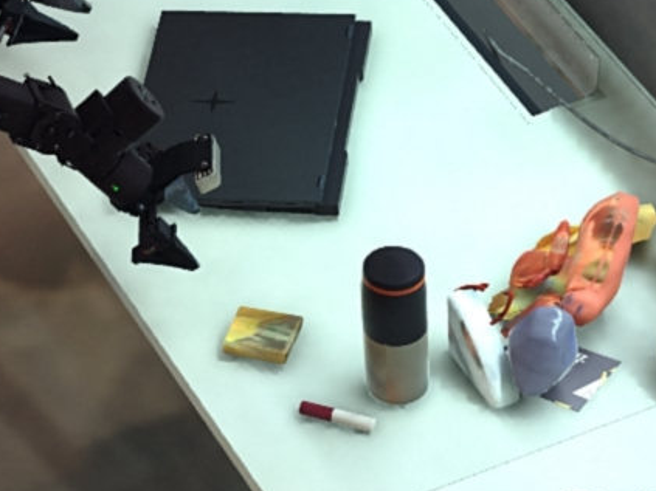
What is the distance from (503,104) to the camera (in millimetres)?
4707

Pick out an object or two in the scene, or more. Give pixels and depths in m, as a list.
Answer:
- yellow block [264, 326]: 4.388 m
- cylindrical container [399, 378]: 4.285 m

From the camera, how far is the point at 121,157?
4337 mm

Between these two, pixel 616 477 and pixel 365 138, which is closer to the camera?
pixel 616 477

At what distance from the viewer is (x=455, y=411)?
430.5 cm

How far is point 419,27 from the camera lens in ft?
15.85

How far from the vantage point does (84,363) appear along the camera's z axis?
5.50 meters

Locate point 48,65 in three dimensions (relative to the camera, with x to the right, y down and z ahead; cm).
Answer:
(-34.3, -22.1, 480.5)

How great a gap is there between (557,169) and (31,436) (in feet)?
3.59

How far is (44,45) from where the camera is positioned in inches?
190.41

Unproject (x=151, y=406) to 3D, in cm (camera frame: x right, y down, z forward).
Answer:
(-24.5, 22.4, 542.4)

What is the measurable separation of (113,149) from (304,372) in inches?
12.95

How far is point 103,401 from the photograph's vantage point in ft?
17.84

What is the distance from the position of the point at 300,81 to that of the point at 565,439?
2.214 feet

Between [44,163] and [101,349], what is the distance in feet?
2.92

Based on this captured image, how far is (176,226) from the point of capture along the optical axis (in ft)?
14.26

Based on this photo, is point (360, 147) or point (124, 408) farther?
point (124, 408)
